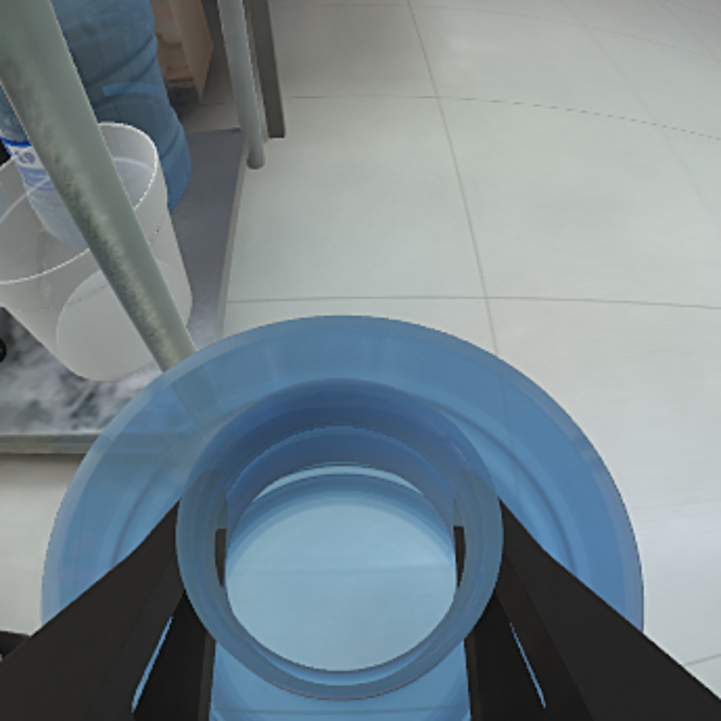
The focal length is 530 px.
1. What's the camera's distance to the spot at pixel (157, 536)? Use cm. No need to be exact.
8 centimeters
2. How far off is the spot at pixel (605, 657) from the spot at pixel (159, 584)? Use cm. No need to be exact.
7 centimeters
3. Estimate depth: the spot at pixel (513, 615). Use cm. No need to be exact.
8 centimeters
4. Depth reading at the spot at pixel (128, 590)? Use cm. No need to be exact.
7 centimeters
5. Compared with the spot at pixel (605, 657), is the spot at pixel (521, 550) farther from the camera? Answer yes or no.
Yes
